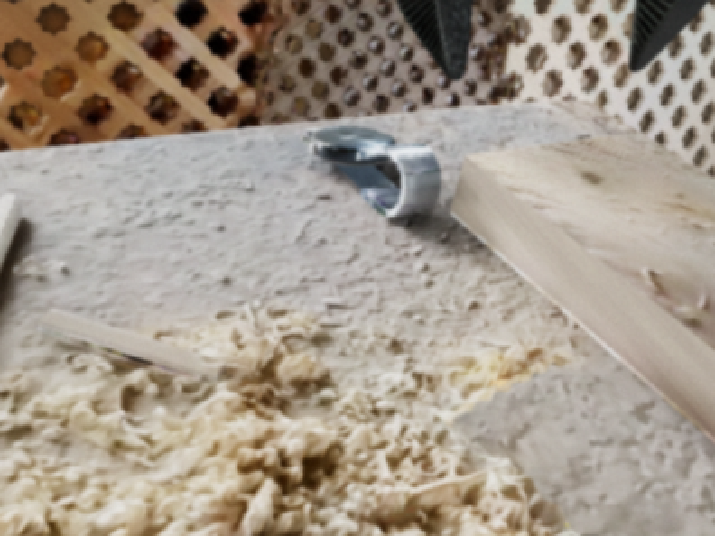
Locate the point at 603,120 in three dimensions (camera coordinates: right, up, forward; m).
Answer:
(0.159, 0.096, 0.597)

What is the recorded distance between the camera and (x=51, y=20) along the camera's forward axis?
1.29m

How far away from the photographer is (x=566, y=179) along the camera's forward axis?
431 millimetres

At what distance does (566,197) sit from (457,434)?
0.14 m

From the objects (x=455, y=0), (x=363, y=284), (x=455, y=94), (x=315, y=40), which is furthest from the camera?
(x=455, y=94)

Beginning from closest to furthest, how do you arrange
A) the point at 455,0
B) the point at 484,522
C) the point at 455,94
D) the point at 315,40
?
1. the point at 484,522
2. the point at 455,0
3. the point at 315,40
4. the point at 455,94

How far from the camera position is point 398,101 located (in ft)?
4.88

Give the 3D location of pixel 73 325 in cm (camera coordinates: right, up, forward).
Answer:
(-10.1, -2.0, 32.8)

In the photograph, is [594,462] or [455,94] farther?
[455,94]

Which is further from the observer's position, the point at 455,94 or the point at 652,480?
the point at 455,94

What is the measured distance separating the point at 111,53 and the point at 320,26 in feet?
1.00

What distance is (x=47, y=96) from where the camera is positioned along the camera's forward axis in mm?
1293

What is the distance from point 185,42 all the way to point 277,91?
15.3 cm

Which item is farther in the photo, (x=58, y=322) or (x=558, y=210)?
(x=558, y=210)

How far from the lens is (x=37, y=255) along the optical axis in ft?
1.20

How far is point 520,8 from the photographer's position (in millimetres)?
1518

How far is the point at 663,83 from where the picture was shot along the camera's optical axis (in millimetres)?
1761

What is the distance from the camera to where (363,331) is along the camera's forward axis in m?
0.36

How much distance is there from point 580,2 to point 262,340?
4.719 feet

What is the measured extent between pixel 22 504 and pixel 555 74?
1509mm

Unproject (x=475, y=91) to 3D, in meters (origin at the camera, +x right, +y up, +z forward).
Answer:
(0.201, 0.301, 1.578)

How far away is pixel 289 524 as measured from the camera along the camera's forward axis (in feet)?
0.88

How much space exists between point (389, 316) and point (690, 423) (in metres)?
0.12
